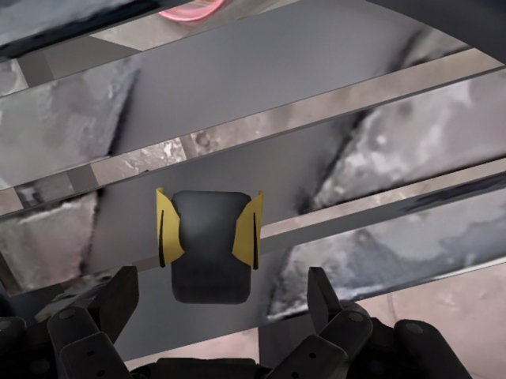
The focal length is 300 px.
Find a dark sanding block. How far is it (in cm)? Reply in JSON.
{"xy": [220, 221], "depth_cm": 17.6}
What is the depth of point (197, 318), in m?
0.21
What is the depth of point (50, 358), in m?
0.10
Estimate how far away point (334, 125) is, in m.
0.18
